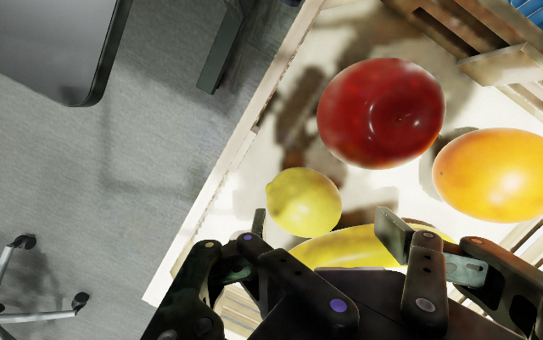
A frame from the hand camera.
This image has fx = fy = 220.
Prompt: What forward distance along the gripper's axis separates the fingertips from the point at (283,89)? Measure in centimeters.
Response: 3.8cm

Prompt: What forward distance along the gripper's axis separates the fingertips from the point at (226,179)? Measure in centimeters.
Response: 3.8cm

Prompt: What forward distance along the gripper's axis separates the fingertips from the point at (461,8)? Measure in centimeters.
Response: 0.8cm

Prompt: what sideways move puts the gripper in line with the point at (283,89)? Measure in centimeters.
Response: left: 2.5cm

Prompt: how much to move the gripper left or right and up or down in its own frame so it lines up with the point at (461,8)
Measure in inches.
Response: right: 3.4in; up: 5.4in

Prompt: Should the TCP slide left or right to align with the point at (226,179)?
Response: left

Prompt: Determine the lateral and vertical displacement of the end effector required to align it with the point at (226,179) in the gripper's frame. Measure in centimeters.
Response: left: 7.7cm; up: 1.5cm

